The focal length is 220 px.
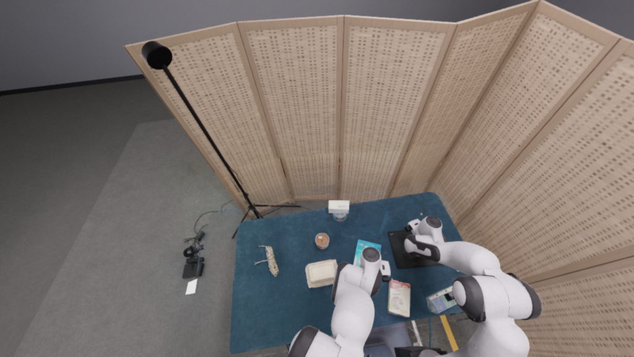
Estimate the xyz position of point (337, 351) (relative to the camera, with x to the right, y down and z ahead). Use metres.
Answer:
(0.047, 0.400, 0.507)

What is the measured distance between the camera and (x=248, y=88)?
1.282m

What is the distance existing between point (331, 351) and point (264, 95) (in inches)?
50.37

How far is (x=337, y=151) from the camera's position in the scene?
1.738 meters

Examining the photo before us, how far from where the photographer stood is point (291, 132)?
5.185 feet

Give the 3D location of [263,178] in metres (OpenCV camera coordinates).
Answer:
(-0.474, 0.003, 1.931)

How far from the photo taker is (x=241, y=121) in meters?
1.421

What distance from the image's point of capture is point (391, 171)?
171.7cm

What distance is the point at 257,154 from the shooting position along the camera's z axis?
1689mm

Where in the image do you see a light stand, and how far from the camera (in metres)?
[161, 57], 0.920 metres

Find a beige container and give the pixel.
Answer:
[314, 270]

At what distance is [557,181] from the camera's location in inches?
41.54

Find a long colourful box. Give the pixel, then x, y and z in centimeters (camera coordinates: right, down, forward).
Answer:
(436, 299), at (61.3, 61.6, 111.7)

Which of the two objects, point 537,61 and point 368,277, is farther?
point 537,61

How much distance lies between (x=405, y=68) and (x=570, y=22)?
0.627m

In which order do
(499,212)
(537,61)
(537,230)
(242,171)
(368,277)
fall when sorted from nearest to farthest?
1. (368,277)
2. (537,61)
3. (537,230)
4. (499,212)
5. (242,171)

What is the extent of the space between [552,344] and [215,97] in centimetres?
235.7

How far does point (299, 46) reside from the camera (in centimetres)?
111.2

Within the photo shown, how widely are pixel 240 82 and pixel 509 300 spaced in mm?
1447

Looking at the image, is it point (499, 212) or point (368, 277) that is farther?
point (499, 212)
